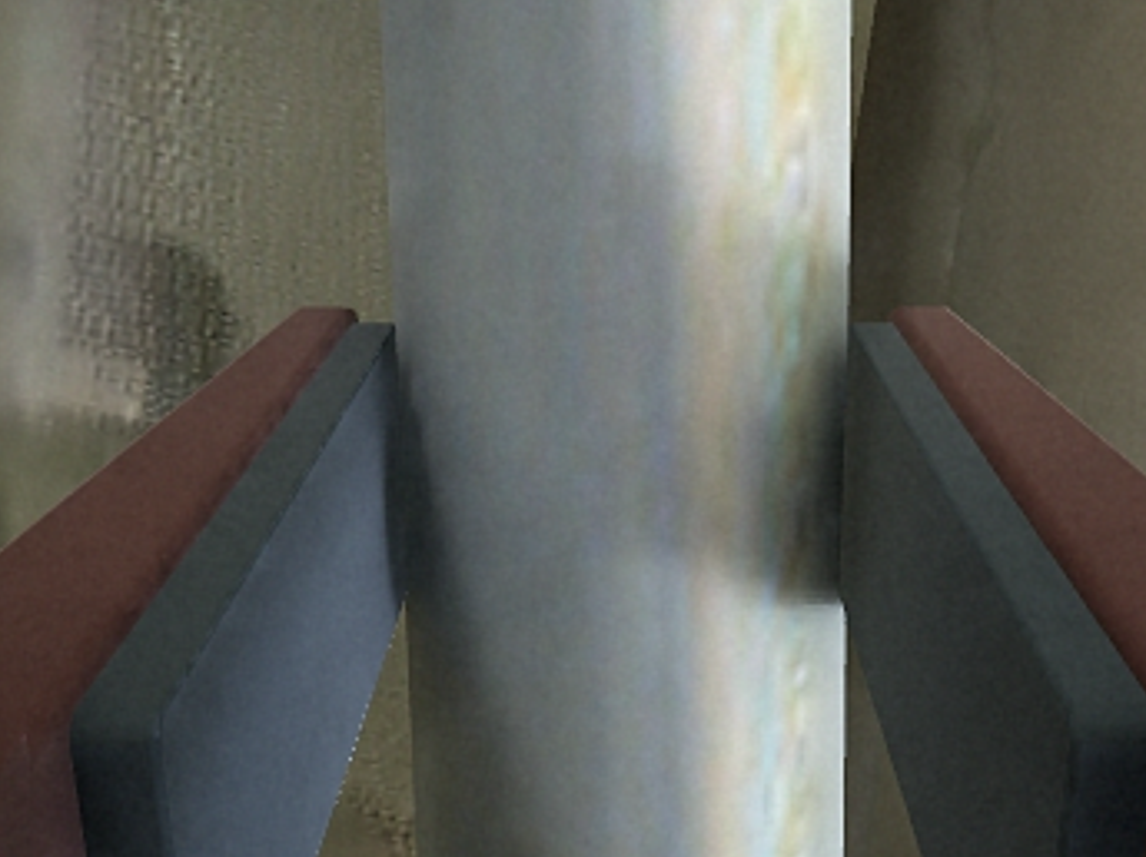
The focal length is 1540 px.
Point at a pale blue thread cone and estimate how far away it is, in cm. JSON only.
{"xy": [579, 506], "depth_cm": 9.8}
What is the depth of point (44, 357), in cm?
20.2
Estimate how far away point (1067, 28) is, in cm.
26.4
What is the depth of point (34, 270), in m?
0.201
